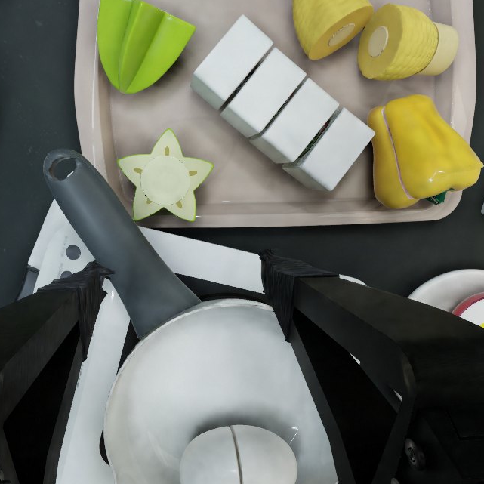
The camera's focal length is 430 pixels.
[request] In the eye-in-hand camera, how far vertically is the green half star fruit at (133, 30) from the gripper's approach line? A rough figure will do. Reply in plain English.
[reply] The TCP, moving up or down in the tool frame to center on the green half star fruit at (133, 30), needs to go 7 cm up.
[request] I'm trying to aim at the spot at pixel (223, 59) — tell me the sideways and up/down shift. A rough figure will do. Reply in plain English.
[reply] For the TCP to aim directly at the spot at pixel (223, 59), the required in-plane correction is 2 cm right and 5 cm up.
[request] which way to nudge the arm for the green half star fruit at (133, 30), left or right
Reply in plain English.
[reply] To bring the tool in line with the green half star fruit at (133, 30), nudge it left.
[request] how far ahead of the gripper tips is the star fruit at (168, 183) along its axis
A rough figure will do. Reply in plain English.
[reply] Looking down the gripper's axis, the fingertips are behind the star fruit at (168, 183) by 8 cm.
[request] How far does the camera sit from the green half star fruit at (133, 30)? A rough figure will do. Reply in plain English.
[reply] The camera sees the green half star fruit at (133, 30) at a depth of 20 cm.
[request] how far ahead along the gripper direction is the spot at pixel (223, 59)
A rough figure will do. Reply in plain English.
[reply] The gripper's remaining advance to be level with the spot at pixel (223, 59) is 10 cm.
